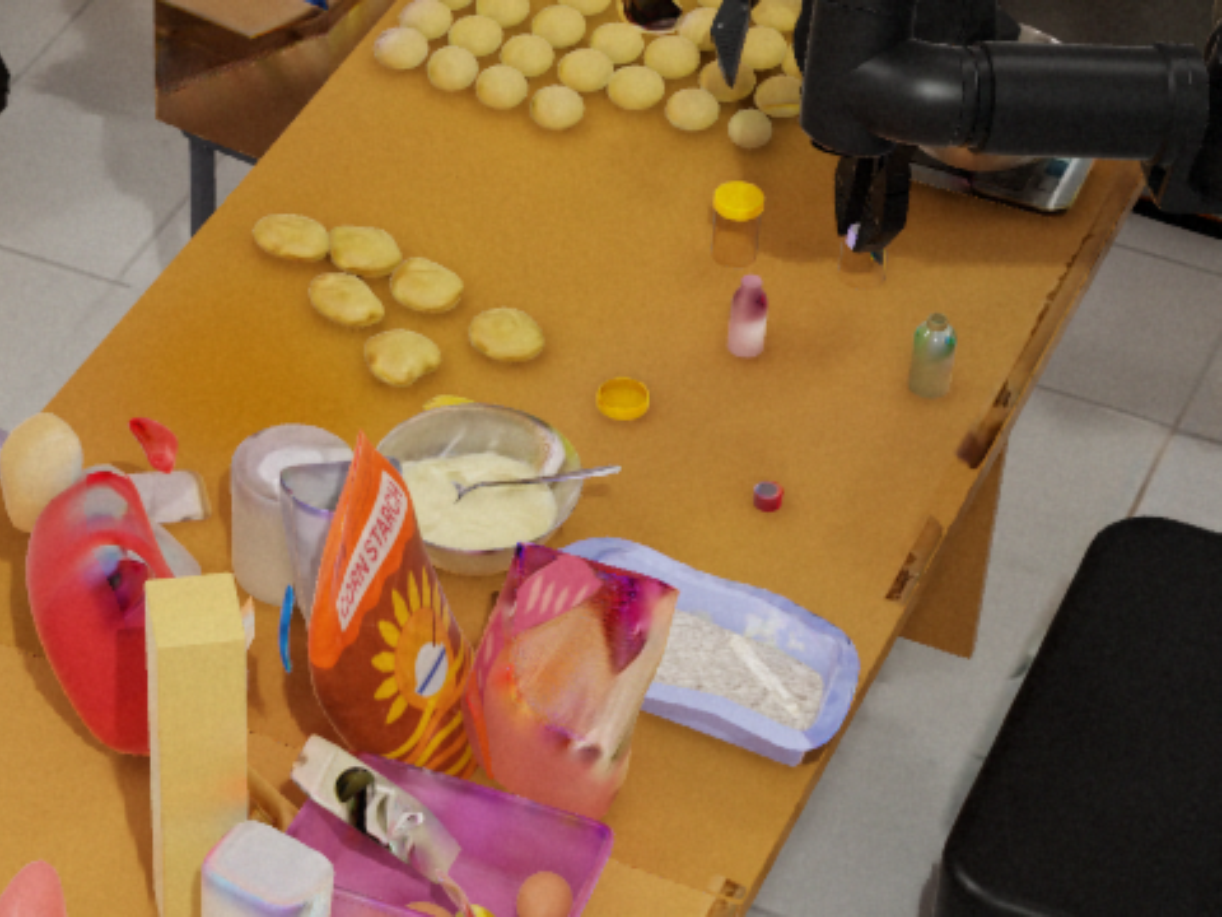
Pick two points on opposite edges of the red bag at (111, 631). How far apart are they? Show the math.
Physical size ≈ 26.3 cm
Edges: (60, 418), (141, 753)
Size in the image = √((141 - 60)² + (753 - 418)²) = 345 px
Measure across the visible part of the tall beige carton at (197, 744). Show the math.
Physical size ≈ 7.1 cm
Edges: (150, 746), (246, 743)
Size in the image = √((246 - 150)² + (746 - 743)²) = 96 px
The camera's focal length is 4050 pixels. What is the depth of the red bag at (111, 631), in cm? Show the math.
Distance from the camera = focal length × physical size / size in the image = 4050 × 26.3 / 345 = 308.7 cm
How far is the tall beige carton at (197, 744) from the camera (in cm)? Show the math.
Distance from the camera = focal length × physical size / size in the image = 4050 × 7.1 / 96 = 299.5 cm
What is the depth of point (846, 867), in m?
4.069
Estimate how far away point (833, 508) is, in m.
3.370
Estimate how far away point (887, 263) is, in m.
3.621
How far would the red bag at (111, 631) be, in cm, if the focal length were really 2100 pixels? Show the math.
Distance from the camera = focal length × physical size / size in the image = 2100 × 26.3 / 345 = 160.1 cm
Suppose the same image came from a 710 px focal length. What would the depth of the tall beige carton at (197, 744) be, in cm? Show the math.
Distance from the camera = focal length × physical size / size in the image = 710 × 7.1 / 96 = 52.5 cm
